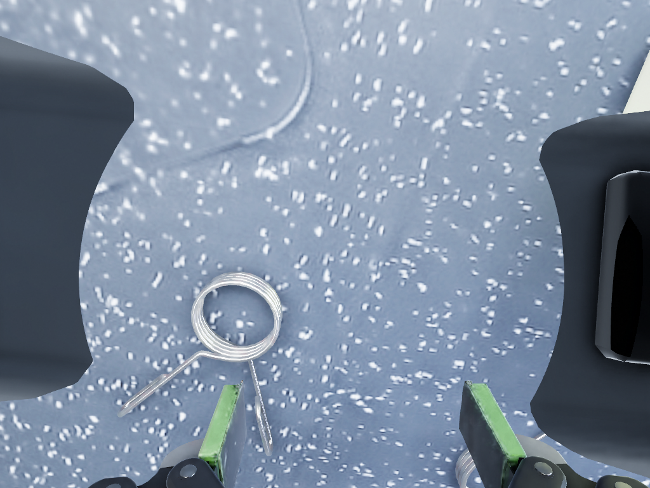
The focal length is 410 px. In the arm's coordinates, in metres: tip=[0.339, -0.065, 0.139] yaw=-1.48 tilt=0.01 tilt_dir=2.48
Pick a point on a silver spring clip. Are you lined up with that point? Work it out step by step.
Silver spring clip: pixel (235, 278)
Going straight down, the gripper lands at: (342, 286)
Offset right in the image ≈ -0.069 m
Offset up in the image ≈ 0.011 m
Image right, in the arm's axes = (cos(yaw), sin(yaw)) = (cos(-1.48), sin(-1.48)) = (0.091, -0.996)
Image up, in the arm's axes = (-sin(yaw), cos(yaw)) = (0.996, 0.091)
Move = offset right * image right + offset up * image up = -0.069 * (0.091, -0.996) + 0.011 * (0.996, 0.091) = (0.005, 0.070) m
Goal = tip + move = (0.339, -0.065) + (0.005, 0.070) = (0.344, 0.005) m
Distance to move = sqrt(0.005^2 + 0.070^2) = 0.070 m
Lined up (within 0.02 m)? 0.070 >= 0.02, so no
